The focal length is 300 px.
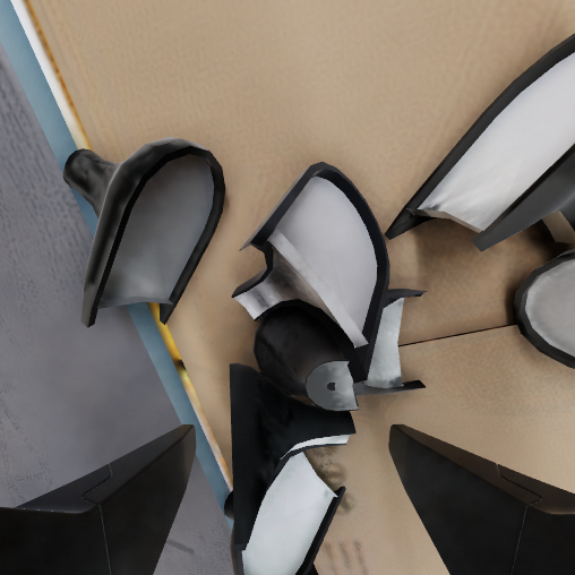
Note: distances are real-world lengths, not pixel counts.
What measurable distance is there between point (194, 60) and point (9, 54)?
5.9 centimetres

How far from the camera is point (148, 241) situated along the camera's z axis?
10.3 centimetres

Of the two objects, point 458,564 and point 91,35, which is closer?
point 458,564

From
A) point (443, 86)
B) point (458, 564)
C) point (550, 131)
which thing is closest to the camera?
point (458, 564)

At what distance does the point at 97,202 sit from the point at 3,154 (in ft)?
0.134

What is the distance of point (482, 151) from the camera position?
0.108 m

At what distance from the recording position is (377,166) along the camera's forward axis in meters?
0.117

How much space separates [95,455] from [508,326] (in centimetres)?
19.2

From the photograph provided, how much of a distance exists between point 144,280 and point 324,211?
0.067 m

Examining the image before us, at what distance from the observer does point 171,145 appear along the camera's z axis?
8.9 centimetres

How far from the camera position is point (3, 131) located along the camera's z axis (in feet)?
0.361

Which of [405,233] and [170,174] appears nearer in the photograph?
[170,174]

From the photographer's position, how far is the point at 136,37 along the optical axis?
0.117 m

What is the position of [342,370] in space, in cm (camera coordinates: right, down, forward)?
(1.4, 2.4, 7.6)

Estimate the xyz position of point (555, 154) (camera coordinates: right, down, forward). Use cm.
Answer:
(6.3, -2.9, 8.4)

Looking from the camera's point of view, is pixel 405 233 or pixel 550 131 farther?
pixel 405 233

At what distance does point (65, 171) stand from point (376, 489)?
186mm

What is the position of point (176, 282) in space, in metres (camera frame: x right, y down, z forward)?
(-0.047, 0.001, 0.124)

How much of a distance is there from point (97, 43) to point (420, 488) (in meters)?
0.179

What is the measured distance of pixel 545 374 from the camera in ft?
0.391

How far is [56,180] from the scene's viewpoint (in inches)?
4.36

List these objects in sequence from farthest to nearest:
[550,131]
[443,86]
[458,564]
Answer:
1. [443,86]
2. [550,131]
3. [458,564]

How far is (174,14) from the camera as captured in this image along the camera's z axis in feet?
0.380
